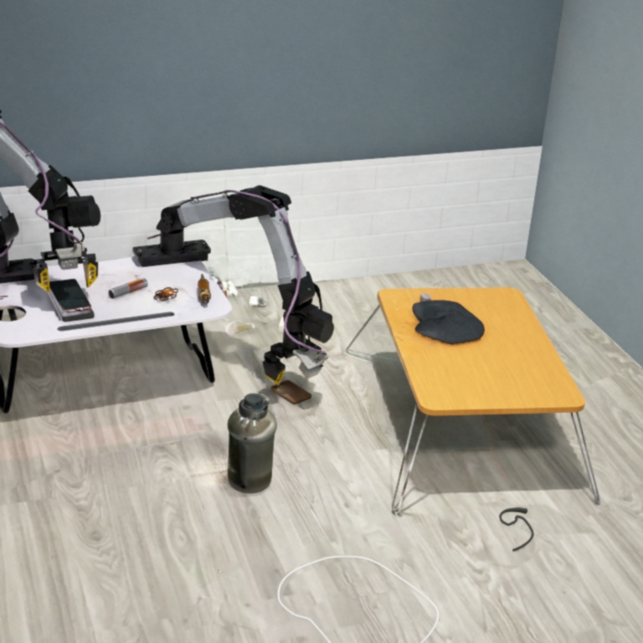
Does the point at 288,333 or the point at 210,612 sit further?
the point at 288,333

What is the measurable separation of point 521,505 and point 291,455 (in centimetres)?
55.8

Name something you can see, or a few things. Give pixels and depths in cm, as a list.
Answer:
- side table (501,376): 313.3 cm
- dark bottle (248,458): 299.8 cm
- black cloth (450,321): 330.0 cm
- phone (69,289): 327.8 cm
- brown wallet (300,393): 342.7 cm

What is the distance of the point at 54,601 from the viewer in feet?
8.84

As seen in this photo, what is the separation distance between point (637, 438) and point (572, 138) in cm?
98.8

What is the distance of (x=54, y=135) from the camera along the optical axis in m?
3.52

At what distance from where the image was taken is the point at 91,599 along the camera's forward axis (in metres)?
2.71

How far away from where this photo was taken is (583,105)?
3817 mm

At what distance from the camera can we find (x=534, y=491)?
3.14 metres

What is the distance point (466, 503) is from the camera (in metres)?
3.08

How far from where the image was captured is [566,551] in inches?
116.00

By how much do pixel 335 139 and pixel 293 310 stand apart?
2.425ft

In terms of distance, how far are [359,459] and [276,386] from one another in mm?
360

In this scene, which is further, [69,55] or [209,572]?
[69,55]

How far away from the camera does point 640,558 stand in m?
2.94

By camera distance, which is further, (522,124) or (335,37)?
(522,124)

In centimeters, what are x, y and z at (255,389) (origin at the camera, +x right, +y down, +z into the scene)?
(-17.1, 17.7, 345.5)

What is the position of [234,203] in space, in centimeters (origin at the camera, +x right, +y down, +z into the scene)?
(-21.4, -28.8, 326.1)
